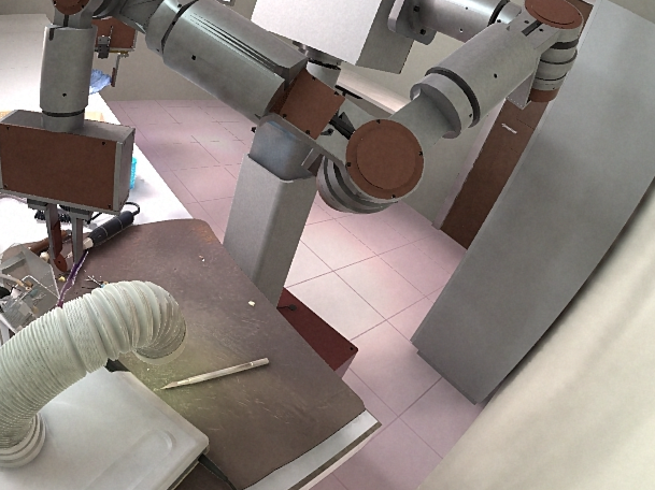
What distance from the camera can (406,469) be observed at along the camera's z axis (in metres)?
1.275

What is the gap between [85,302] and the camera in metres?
0.275

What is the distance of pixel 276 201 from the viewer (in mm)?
824

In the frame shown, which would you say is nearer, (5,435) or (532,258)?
(5,435)

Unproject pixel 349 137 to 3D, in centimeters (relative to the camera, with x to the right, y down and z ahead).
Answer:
(1.8, -9.1, 32.4)

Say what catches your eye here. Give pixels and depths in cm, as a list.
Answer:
- metal carving instrument (186, 382): 44.9 cm
- rotary grinding handpiece (97, 238): 56.4 cm
- white dust extractor (68, 393): 31.7 cm

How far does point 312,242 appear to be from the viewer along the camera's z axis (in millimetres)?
2305

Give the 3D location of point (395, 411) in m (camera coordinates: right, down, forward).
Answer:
(0.271, 0.673, 1.492)

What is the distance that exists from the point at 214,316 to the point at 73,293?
0.711ft

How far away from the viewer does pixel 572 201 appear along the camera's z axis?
1185 millimetres

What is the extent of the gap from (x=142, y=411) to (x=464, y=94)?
17.94 inches

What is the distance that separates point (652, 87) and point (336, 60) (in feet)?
3.448

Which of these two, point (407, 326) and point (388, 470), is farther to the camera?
point (407, 326)

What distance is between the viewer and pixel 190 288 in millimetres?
590

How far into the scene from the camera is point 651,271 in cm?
50.4

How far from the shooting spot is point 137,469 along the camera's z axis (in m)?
0.291

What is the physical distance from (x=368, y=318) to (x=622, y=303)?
4.607 ft

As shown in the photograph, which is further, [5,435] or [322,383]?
[322,383]
